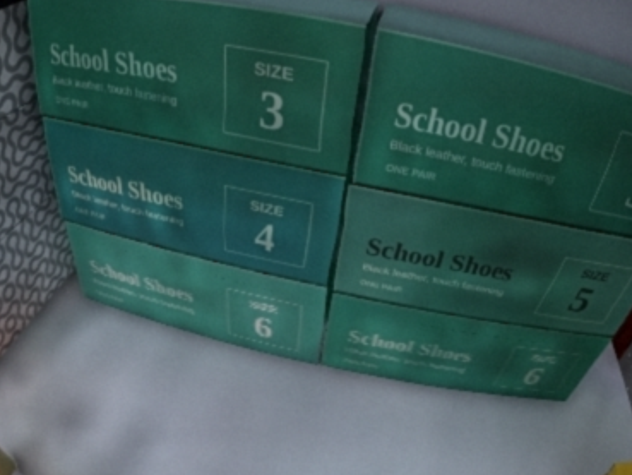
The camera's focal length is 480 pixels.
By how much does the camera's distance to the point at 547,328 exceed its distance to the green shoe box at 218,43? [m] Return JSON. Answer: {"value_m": 0.111}
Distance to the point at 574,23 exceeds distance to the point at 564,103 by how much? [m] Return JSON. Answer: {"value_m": 0.063}
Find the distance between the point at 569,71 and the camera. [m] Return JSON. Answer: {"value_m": 0.295}
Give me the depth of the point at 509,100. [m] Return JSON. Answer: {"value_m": 0.311}
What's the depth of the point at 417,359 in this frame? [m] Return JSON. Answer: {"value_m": 0.489}
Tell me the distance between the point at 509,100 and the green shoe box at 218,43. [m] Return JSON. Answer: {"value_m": 0.216}
